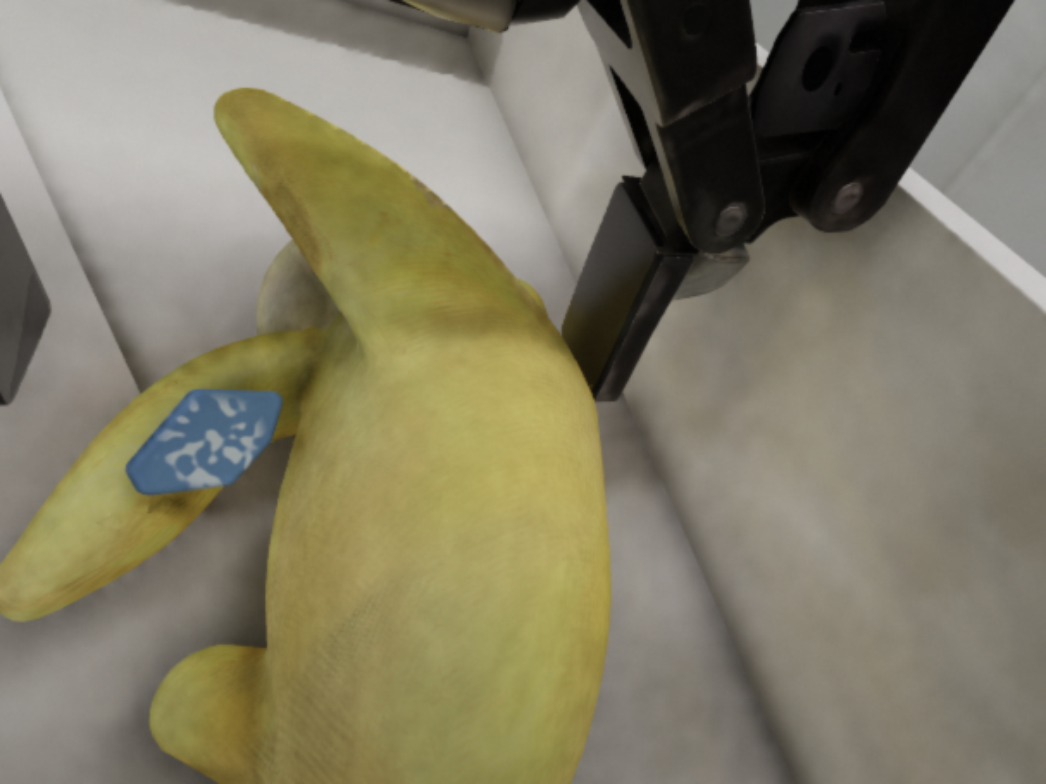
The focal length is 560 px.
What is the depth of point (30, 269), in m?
0.082
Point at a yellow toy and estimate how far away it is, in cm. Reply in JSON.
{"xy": [381, 691], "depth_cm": 6.0}
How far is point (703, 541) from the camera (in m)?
0.141
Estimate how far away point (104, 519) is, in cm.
6.7
